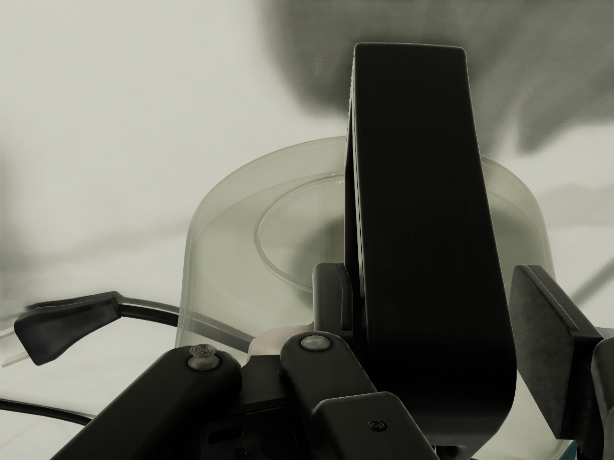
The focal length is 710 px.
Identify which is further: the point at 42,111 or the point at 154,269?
the point at 154,269

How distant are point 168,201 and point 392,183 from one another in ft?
0.392

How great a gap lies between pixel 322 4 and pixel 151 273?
14.4cm

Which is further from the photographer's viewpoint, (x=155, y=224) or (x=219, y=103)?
(x=155, y=224)

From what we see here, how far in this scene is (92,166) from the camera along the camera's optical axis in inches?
8.97

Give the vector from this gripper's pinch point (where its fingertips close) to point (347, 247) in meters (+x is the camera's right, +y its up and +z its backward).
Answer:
(-0.018, 0.012, -0.013)

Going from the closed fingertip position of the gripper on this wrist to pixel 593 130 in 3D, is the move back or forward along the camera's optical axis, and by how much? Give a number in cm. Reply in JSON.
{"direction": "forward", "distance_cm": 4.6}

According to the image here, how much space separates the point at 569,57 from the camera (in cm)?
18.9

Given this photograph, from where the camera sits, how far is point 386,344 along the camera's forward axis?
12.2 cm

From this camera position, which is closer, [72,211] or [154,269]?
[72,211]

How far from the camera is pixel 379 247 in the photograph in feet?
0.437

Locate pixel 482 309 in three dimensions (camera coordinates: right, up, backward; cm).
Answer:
(3.1, -1.4, -12.7)

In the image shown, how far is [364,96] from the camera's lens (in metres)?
0.155

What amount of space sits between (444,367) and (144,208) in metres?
0.151

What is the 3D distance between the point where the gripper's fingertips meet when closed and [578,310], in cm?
3.8

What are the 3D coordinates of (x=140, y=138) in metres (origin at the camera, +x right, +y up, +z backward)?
(-0.050, 0.028, -0.216)

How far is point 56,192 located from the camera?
23.9 centimetres

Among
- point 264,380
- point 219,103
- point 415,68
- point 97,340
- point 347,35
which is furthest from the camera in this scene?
point 97,340

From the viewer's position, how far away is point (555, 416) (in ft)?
0.444

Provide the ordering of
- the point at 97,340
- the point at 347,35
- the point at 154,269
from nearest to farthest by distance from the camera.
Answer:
1. the point at 347,35
2. the point at 154,269
3. the point at 97,340

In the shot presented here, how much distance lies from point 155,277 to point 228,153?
8.4 cm

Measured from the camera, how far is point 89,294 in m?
0.296

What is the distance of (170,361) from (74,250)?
0.170 meters

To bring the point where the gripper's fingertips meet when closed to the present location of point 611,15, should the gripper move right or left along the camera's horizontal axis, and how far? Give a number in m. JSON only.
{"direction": "right", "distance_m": 0.048}

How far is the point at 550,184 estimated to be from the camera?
0.767 ft

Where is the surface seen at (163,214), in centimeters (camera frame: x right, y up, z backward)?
(-5.0, 0.5, -24.9)

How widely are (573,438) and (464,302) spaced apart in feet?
0.113
